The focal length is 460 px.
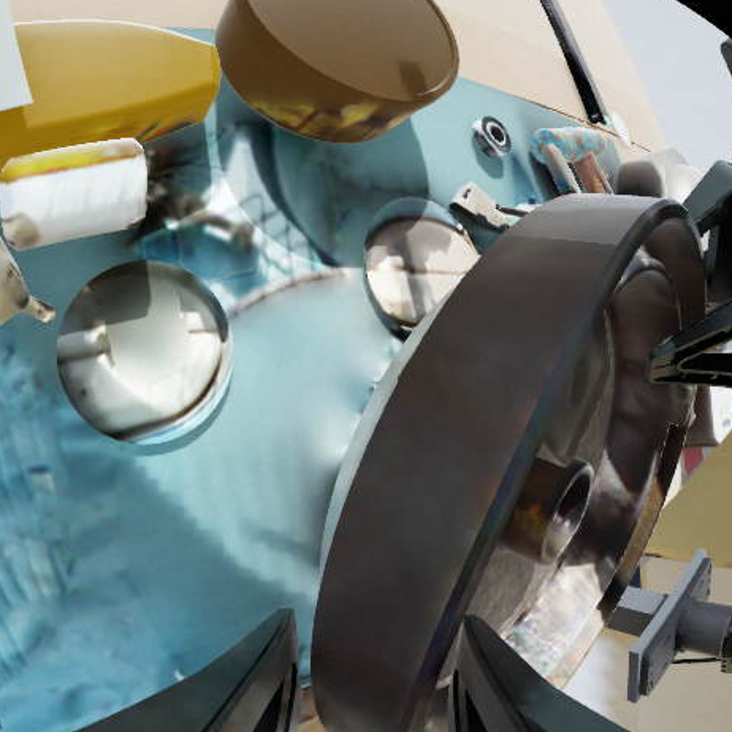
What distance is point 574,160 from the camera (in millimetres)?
301

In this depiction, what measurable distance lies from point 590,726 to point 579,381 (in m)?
0.046

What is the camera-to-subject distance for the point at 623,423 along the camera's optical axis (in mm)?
177

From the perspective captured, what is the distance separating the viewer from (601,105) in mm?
352

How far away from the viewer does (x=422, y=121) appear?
24.1 centimetres

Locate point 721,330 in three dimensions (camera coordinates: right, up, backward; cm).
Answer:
(11.3, 1.4, -11.5)

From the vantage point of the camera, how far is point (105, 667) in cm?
12.9

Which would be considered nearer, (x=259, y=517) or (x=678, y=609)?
(x=259, y=517)

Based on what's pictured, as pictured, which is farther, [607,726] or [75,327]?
[75,327]

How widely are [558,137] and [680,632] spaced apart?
1.630 feet

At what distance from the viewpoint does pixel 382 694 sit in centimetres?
5.1

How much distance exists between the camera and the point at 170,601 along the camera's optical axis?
14.9cm

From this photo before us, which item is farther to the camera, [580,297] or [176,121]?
[176,121]

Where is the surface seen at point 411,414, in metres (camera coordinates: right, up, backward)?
(0.006, -0.006, -0.060)

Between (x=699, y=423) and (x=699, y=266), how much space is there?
378 mm

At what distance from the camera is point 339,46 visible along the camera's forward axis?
15.7cm

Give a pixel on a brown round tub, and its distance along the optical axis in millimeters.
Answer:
(352, 32), 162 millimeters

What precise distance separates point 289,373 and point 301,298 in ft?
0.106

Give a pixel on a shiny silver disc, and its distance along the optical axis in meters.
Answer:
[178,358], 0.159 meters
